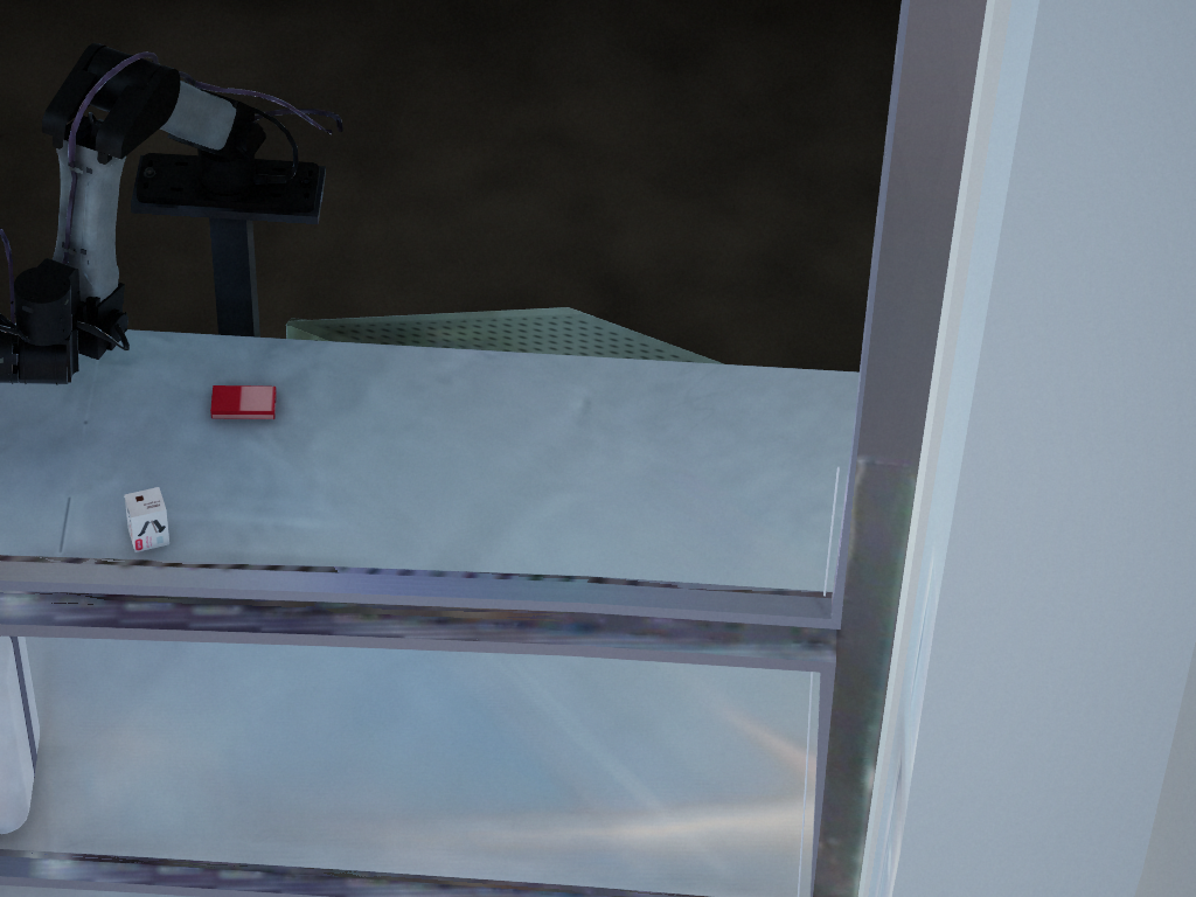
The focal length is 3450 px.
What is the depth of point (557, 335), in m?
3.858
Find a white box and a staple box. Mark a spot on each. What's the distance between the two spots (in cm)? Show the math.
White box: at (151, 510), depth ≈ 350.5 cm
Staple box: at (259, 405), depth ≈ 365.8 cm
Difference in the image plane ≈ 14.5 cm
Depth difference = 365.8 − 350.5 = 15.3 cm
Total distance = √(difference in the image plane² + depth difference²) = √(14.5² + 15.3²) = 21.1 cm
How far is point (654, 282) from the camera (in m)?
4.633
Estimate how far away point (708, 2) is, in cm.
499.6
